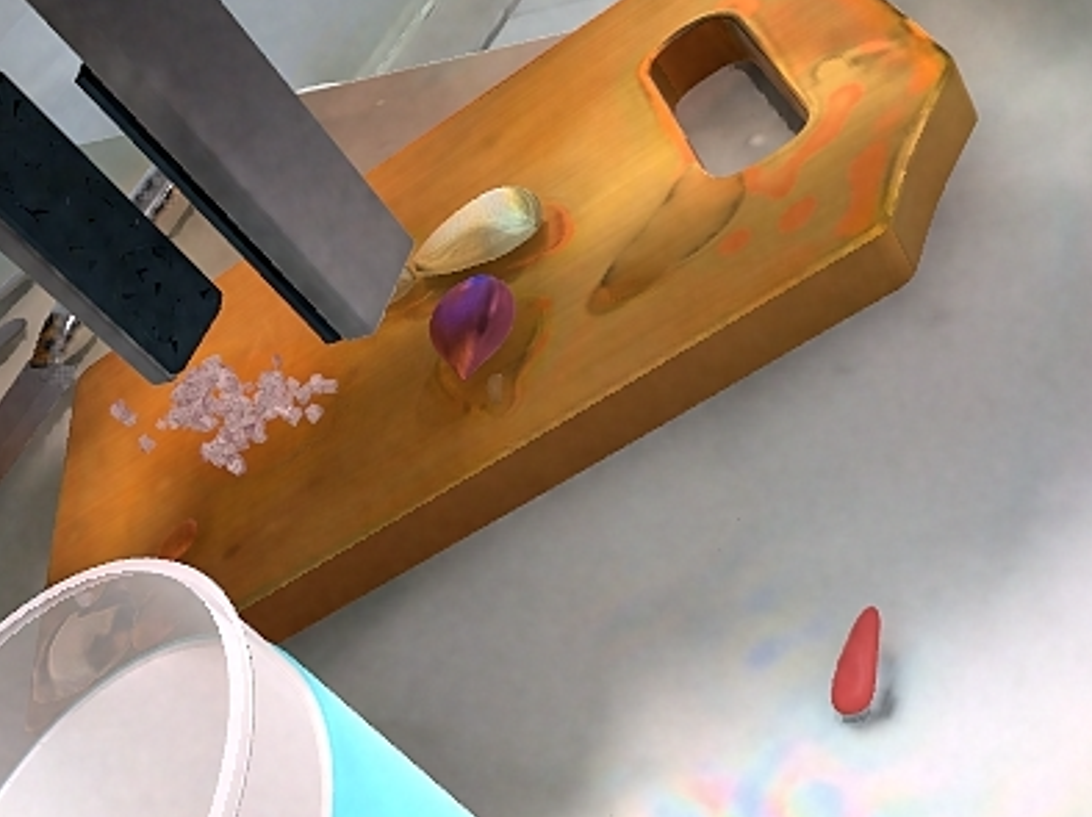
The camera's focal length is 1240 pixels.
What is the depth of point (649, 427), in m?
0.234
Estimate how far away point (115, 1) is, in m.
0.150
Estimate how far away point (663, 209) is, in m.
0.252
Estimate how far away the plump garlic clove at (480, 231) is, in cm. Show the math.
Physical size ≈ 3.3 cm
Opposite edges: (413, 265), (540, 201)
Size in pixels = √((540 - 413)² + (265 - 201)²) = 142 px
Depth = focal length · physical size / size in pixels = 1240 · 3.3 / 142 = 28.8 cm
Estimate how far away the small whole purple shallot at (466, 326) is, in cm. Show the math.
Physical size ≈ 1.9 cm
Opposite edges: (439, 354), (506, 287)
Size in pixels = √((506 - 439)² + (354 - 287)²) = 95 px
Depth = focal length · physical size / size in pixels = 1240 · 1.9 / 95 = 24.8 cm
